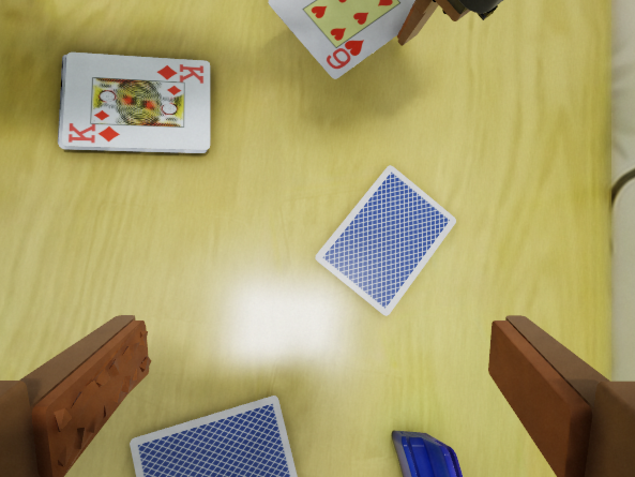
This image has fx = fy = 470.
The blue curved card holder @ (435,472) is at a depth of 26.7 cm.
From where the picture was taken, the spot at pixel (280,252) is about 30.5 cm away.
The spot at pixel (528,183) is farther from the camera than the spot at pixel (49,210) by 5.3 cm.
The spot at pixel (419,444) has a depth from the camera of 27.3 cm.
